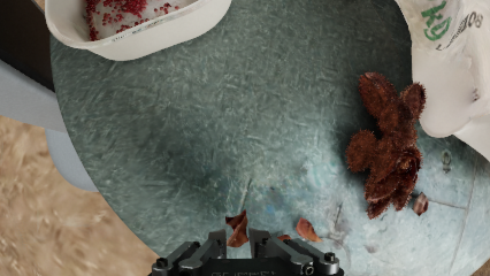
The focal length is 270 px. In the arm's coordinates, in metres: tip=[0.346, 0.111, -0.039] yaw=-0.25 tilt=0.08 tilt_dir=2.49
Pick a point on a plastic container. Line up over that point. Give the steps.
Plastic container: at (84, 27)
Spot straight below the gripper: (237, 219)
Error right in the image ≈ -0.184 m
Error up in the image ≈ 0.224 m
Image right, in the arm's axes = (cos(yaw), sin(yaw)) = (cos(-0.25), sin(-0.25)) = (0.969, -0.247)
Image up, in the arm's axes = (-sin(yaw), cos(yaw)) = (0.247, 0.969)
Move = error right · image right + error up · image up = -0.184 · (0.969, -0.247) + 0.224 · (0.247, 0.969) = (-0.123, 0.263) m
Target = tip + move = (0.346, 0.111) + (-0.123, 0.263) = (0.223, 0.374) m
Distance to move = √((-0.123)² + 0.263²) = 0.290 m
Lined up to begin with (within 0.02 m)? 0.290 ≥ 0.02, so no
